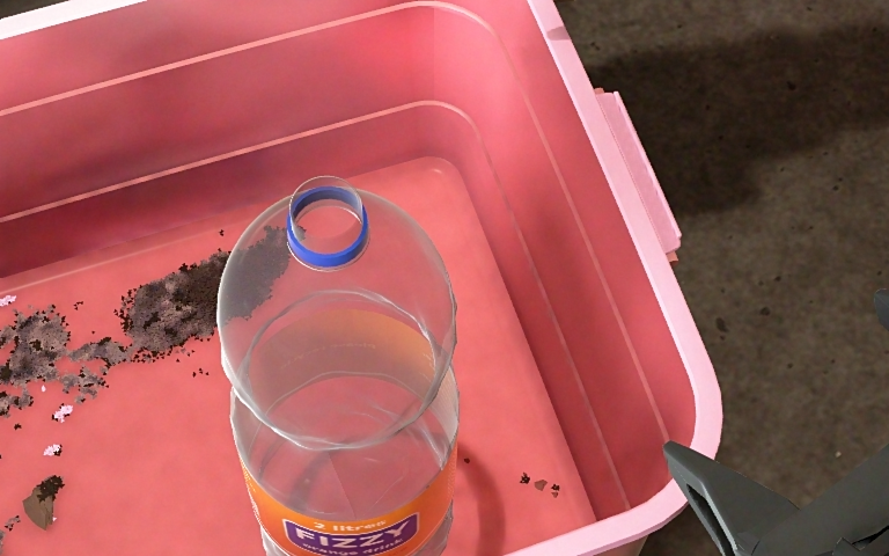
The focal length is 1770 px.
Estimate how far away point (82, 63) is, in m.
0.895
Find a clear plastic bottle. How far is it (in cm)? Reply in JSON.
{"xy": [360, 361], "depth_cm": 66.6}
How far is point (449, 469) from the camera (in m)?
0.826
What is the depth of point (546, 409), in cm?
100.3
